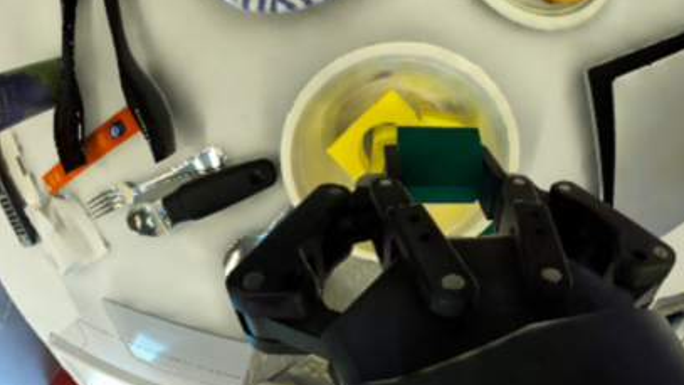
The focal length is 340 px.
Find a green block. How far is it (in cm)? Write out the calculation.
Pixel: (454, 174)
Edge pixels: (440, 126), (440, 203)
Size in pixels = 203 − 126 = 77 px
Actual size ≈ 3.7 cm
Depth = focal length × actual size / size in pixels = 340 × 3.7 / 77 = 16.3 cm
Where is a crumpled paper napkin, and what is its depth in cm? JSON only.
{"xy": [66, 229], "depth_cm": 28.7}
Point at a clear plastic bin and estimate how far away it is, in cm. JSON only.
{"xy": [214, 355], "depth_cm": 32.7}
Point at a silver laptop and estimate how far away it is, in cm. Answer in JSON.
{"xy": [652, 135], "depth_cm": 22.0}
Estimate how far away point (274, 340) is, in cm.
8.0
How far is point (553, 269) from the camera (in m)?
0.072
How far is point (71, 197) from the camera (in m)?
0.287
